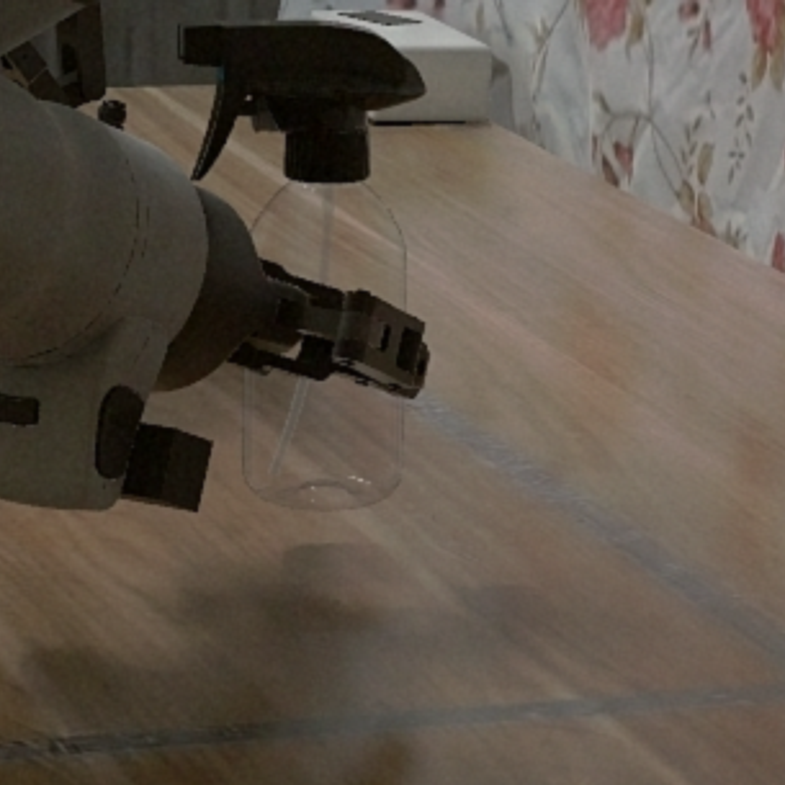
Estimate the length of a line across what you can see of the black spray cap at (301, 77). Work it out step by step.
True size ≈ 6.0 cm
Edges: (299, 182), (303, 20)
Size in the image = √((303 − 299)² + (182 − 20)²) = 162 px
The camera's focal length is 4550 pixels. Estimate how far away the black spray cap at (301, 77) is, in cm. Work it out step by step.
Depth = focal length × true size ÷ size in the image = 4550 × 6.0 ÷ 162 = 168.5 cm
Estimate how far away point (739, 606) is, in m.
1.669
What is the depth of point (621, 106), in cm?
247.6
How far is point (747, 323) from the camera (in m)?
2.146
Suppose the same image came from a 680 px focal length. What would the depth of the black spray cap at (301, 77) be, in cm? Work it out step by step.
Depth = focal length × true size ÷ size in the image = 680 × 6.0 ÷ 162 = 25.2 cm
